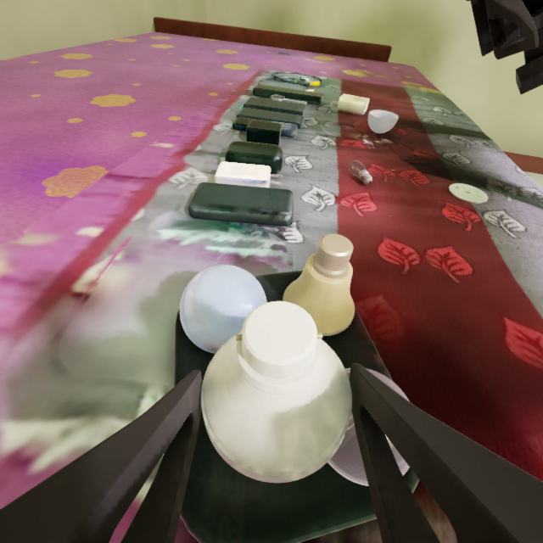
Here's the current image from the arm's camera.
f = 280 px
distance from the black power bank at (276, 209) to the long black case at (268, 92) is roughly 20.5 in
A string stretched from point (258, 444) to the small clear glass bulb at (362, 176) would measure 16.5 in.
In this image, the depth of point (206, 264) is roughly 11.2 in.
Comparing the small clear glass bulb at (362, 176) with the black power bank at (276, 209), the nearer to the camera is the black power bank.
